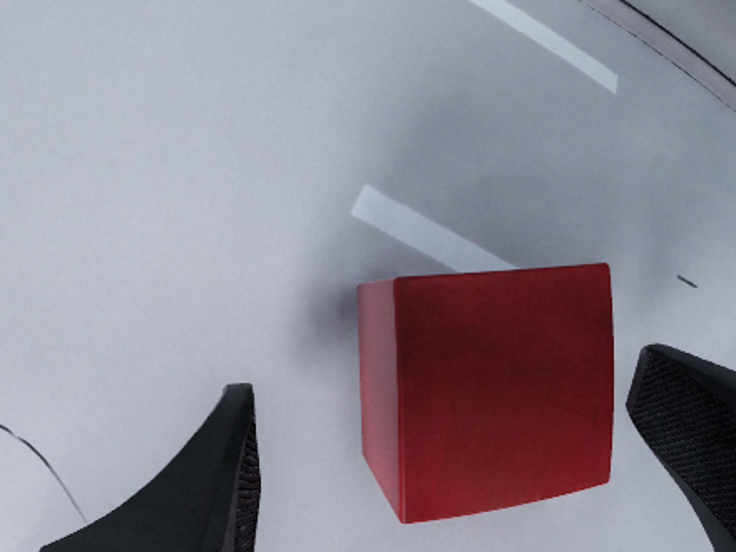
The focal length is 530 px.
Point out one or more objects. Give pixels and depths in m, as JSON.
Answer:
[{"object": "red cube", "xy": [482, 350], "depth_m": 0.101}]

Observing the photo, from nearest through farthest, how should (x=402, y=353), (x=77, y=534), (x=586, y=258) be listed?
(x=77, y=534)
(x=402, y=353)
(x=586, y=258)

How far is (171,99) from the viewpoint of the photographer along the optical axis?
0.141 m

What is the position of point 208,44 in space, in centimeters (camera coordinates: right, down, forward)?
(-4.8, -7.0, 14.4)

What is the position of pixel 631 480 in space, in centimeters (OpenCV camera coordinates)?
(9.3, 7.3, 16.1)

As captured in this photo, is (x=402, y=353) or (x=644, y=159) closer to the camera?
(x=402, y=353)

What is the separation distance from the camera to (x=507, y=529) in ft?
0.503

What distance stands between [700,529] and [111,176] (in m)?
0.249

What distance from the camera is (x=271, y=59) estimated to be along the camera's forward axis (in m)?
0.147

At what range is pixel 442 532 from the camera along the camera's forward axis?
0.150 meters

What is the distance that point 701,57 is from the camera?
0.177m

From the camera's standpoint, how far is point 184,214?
0.141 meters

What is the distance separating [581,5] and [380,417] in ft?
0.531

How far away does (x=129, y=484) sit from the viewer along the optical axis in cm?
13.6

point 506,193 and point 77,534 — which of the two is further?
point 506,193

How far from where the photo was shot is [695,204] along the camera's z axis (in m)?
0.171

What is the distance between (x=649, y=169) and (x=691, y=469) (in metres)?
0.105

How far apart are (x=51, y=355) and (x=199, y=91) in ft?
0.297
